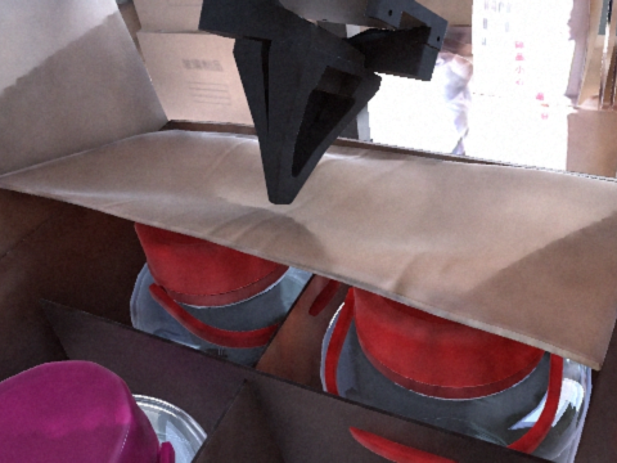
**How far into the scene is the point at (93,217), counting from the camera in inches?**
About 16.8 inches.

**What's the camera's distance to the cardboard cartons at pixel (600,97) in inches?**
About 55.7 inches.

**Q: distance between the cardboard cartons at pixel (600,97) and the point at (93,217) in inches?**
About 53.2 inches.

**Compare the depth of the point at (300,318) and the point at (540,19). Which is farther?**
The point at (540,19).

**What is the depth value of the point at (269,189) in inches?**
About 11.2 inches.

